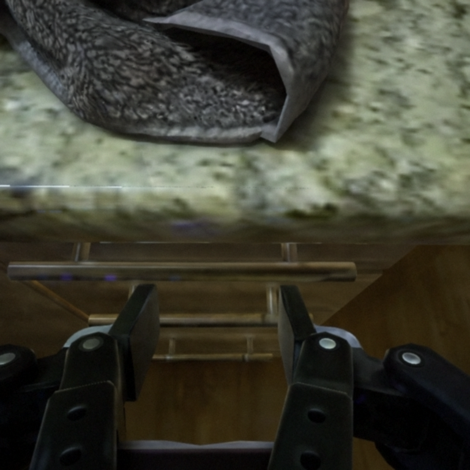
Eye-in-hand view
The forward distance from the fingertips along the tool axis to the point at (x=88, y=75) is 1.9 cm.
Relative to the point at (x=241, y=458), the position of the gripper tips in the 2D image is higher.
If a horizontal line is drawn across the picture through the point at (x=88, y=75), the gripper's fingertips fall below it.
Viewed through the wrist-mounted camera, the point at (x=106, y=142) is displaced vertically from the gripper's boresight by 5.9 cm up.
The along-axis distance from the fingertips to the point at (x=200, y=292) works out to 19.5 cm.
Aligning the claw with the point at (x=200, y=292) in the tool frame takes 2.7 cm to the left and 8.5 cm down.
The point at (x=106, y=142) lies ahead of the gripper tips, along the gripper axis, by 2.6 cm.
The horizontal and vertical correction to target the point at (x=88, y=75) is 4.8 cm to the left and 8.4 cm up.
